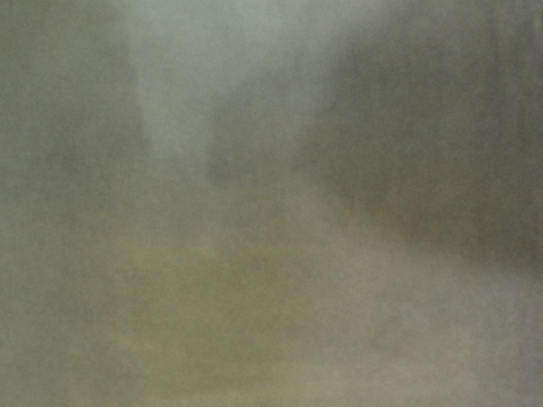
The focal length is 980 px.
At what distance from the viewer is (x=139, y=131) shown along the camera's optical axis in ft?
0.44

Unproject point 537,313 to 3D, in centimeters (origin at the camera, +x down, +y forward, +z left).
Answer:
(1.6, 13.9, -3.8)

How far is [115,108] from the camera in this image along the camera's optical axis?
0.433ft

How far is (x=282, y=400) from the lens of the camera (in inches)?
5.60

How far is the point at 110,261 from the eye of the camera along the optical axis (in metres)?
0.14

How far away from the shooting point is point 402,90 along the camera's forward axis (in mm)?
132

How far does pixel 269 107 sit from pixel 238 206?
0.01 metres

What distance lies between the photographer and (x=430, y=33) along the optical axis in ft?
0.43

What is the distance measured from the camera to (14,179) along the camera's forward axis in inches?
5.28

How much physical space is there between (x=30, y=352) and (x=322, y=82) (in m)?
0.06

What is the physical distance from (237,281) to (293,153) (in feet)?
0.07

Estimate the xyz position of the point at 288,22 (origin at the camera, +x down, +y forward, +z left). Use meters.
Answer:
(-0.024, 0.130, -0.002)

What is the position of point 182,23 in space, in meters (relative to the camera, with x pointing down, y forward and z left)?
(-0.024, 0.129, 0.012)

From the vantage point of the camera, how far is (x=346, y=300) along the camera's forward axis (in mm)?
139

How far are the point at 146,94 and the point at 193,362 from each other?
39mm

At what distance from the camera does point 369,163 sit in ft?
0.44

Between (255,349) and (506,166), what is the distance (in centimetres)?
4.4

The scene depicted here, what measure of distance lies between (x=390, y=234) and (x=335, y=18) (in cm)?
3.1
